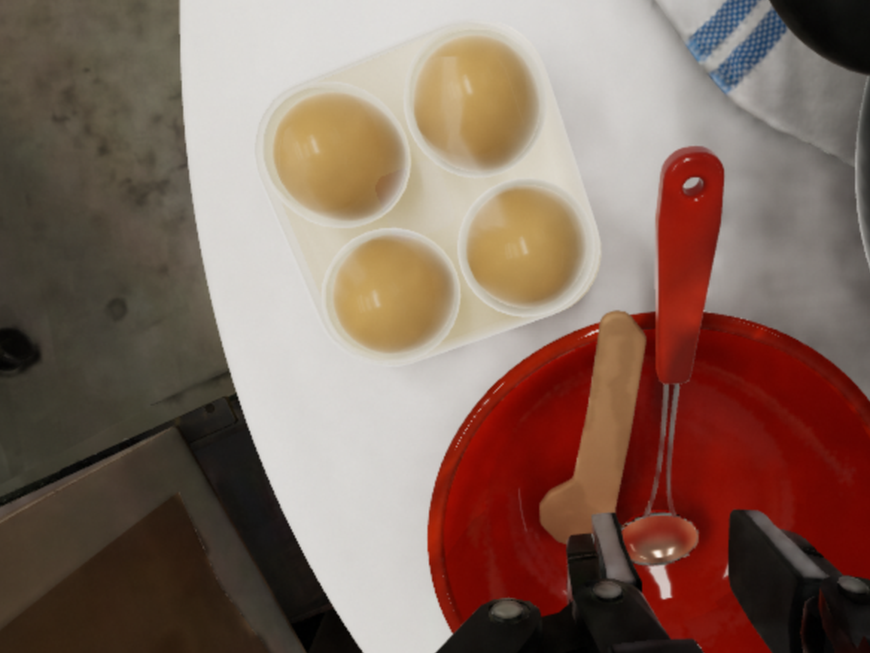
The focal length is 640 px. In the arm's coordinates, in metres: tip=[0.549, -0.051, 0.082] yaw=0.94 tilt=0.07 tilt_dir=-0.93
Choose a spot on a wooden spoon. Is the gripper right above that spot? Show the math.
Wooden spoon: at (577, 501)
Where the gripper would land: (618, 418)
Gap right in the picture: about -0.018 m
Gap up in the picture: about -0.028 m
Picture right, in the arm's axes = (cos(yaw), sin(yaw)) = (cos(0.94), sin(0.94)) = (0.590, 0.808)
Picture up, in the arm's axes = (-sin(yaw), cos(yaw)) = (-0.808, 0.590)
Move = gap right * picture right + gap up * picture up = -0.018 * (0.590, 0.808) + (-0.028) * (-0.808, 0.590) = (0.012, -0.031) m
Target = tip + move = (0.549, -0.051) + (0.012, -0.031) = (0.561, -0.082) m
Distance to move = sqrt(0.012^2 + (-0.031)^2) = 0.033 m
Lined up (within 0.02 m)? 0.033 >= 0.02, so no
